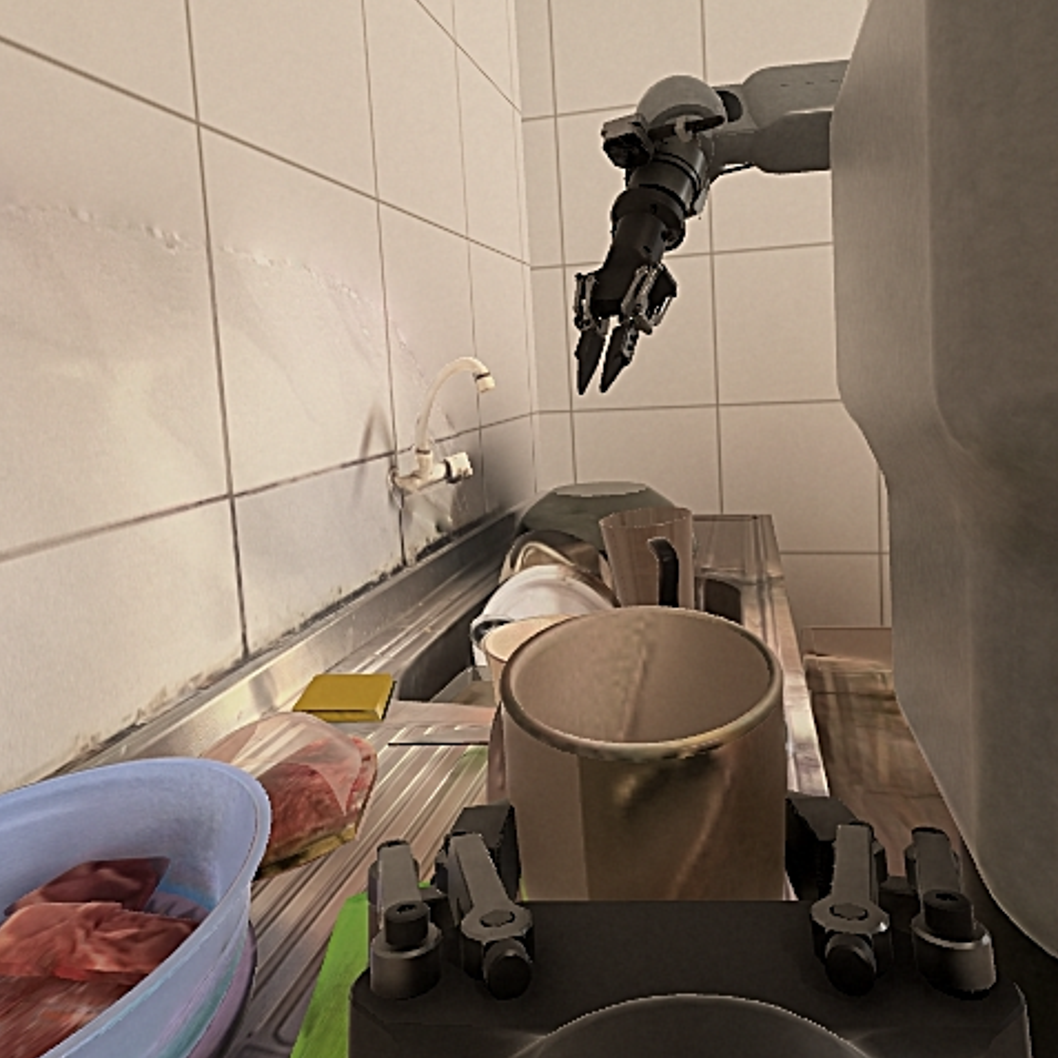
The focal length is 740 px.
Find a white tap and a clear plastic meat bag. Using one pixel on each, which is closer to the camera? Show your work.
White tap: at (460, 464), depth ≈ 105.5 cm
Clear plastic meat bag: at (344, 759), depth ≈ 57.2 cm
Depths: 57.2 < 105.5
Answer: clear plastic meat bag
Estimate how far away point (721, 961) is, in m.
0.108
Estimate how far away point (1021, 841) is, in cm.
23.7
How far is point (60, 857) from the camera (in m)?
0.443
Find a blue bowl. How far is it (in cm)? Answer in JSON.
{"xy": [5, 859], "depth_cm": 43.2}
